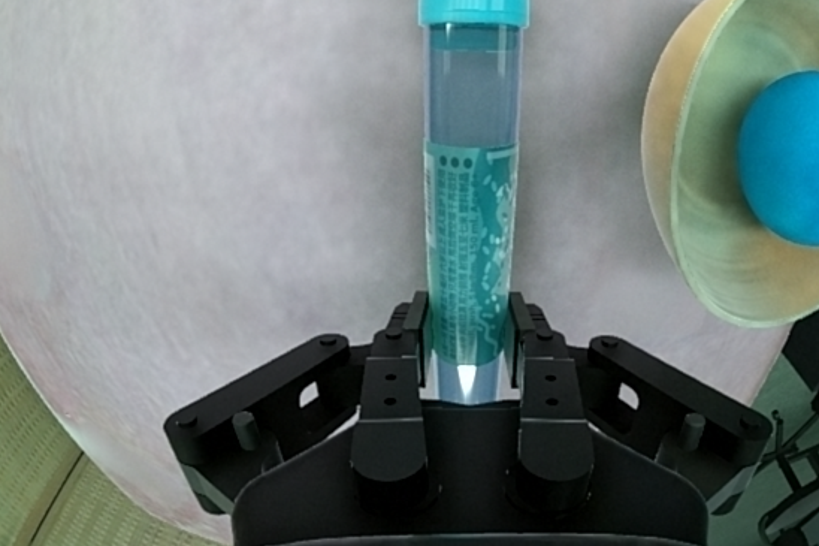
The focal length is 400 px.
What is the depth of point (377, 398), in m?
0.074
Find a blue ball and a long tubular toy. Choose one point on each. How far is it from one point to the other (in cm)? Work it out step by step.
Blue ball: at (810, 189), depth: about 8.8 cm
Long tubular toy: at (464, 87), depth: about 9.7 cm
Offset across the image: about 10.4 cm
Depth offset = 9.7 - 8.8 = 0.9 cm
Distance = sqrt(offset across the image^2 + depth offset^2) = sqrt(10.4^2 + 0.9^2) = 10.4 cm
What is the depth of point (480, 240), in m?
0.116
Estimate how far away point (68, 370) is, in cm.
21.3
